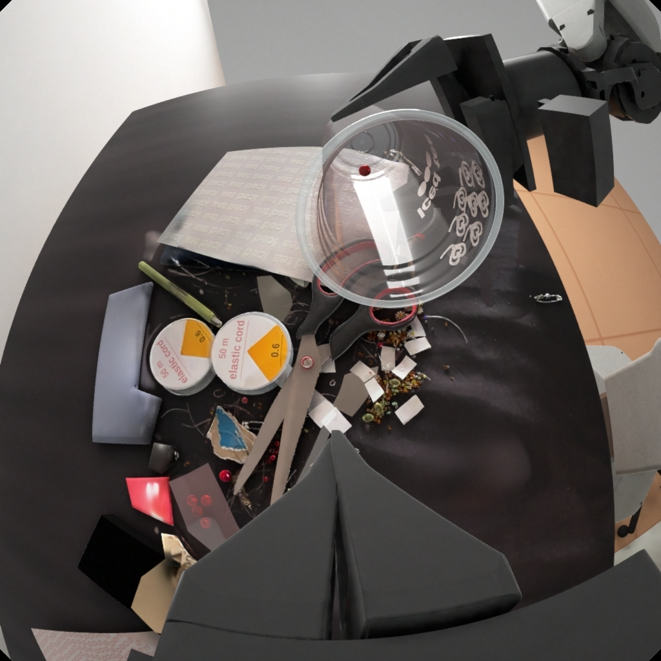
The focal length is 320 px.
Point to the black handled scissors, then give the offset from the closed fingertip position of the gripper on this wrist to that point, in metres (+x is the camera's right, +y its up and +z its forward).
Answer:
[305, 370], offset (-0.020, 0.010, 0.130)

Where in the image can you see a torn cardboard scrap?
(237, 438)

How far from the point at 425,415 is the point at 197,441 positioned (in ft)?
0.58

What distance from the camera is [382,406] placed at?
0.745 ft

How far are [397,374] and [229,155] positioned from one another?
0.973 feet

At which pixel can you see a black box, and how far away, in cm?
(128, 556), 16.2 cm

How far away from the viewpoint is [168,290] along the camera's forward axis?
0.27 m

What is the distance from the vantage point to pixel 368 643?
0.02 m

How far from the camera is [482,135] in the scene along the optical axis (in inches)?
5.45

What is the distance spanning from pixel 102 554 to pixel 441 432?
290 mm

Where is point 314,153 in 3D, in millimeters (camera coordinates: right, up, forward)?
(-19, 210, 336)

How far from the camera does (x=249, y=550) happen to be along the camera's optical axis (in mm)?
37

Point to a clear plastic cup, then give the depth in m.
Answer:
(428, 190), 0.168 m

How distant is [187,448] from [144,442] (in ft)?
0.12

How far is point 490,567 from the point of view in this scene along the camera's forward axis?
2.7 cm

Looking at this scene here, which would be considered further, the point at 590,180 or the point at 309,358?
the point at 309,358

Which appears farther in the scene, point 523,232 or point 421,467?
point 523,232

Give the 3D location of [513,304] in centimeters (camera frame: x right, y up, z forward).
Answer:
(17.4, 2.5, 26.5)

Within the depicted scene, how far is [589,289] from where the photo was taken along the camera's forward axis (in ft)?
3.71

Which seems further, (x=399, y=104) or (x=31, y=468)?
(x=399, y=104)

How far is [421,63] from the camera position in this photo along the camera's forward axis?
0.370 ft

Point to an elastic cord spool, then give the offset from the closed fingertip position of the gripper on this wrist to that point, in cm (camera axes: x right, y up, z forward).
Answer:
(266,342), offset (-5.1, 3.1, 13.7)
